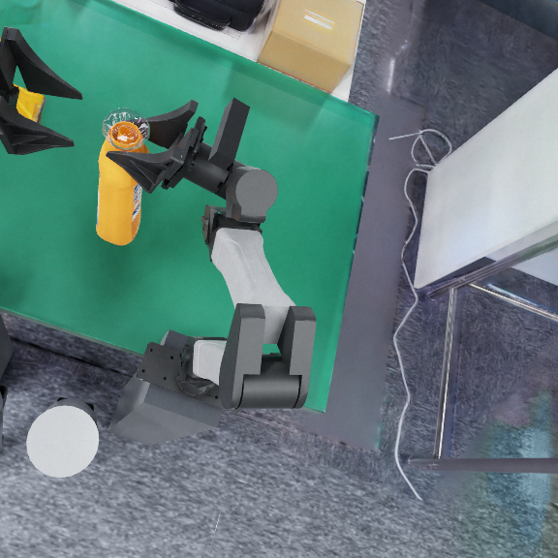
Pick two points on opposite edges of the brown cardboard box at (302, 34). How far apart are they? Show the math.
Real size ≈ 23.5 cm
Edges: (266, 24), (355, 49)
Size in pixels = √((355 - 266)² + (49 - 24)²) = 92 px
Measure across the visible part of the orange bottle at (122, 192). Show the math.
Real size ≈ 6.8 cm
Edges: (98, 191), (141, 193)
Size in pixels = √((141 - 98)² + (193 - 191)²) = 43 px
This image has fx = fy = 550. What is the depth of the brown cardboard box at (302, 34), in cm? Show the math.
Distance from the camera = focal length · real size / size in pixels = 550 · 23.5 / 92 = 140.5 cm
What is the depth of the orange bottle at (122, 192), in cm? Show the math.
Distance from the camera = focal length · real size / size in pixels = 550 · 6.8 / 43 = 87.0 cm
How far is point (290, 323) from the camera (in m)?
0.62
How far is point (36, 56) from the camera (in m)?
0.72
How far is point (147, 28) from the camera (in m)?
1.32
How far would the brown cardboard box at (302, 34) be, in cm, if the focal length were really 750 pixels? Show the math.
Distance from the camera = focal length · real size / size in pixels = 750 · 23.5 / 92 = 191.6 cm
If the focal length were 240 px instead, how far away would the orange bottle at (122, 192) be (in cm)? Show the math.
Distance from the camera = focal length · real size / size in pixels = 240 · 6.8 / 43 = 38.0 cm
